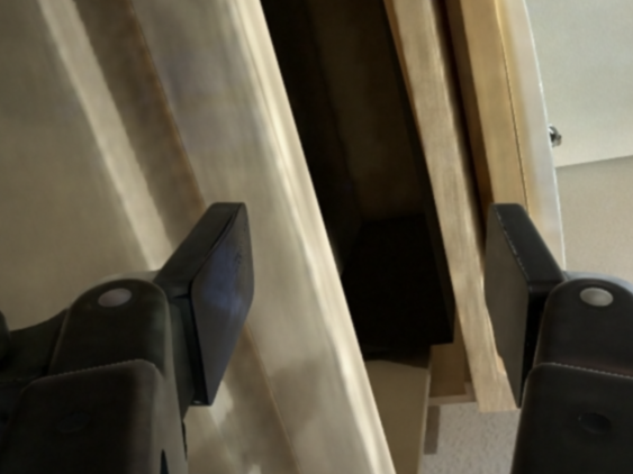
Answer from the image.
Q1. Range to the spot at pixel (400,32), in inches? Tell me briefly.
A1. The camera is 12.2 inches from the spot at pixel (400,32).

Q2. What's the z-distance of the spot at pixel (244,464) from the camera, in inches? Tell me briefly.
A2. About 7.9 inches.

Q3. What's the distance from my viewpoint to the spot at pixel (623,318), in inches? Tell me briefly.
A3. Roughly 2.7 inches.

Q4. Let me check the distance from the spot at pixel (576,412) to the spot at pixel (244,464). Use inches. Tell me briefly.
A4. It comes to 6.7 inches.

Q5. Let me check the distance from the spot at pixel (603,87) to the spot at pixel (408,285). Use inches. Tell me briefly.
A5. Close to 27.3 inches.

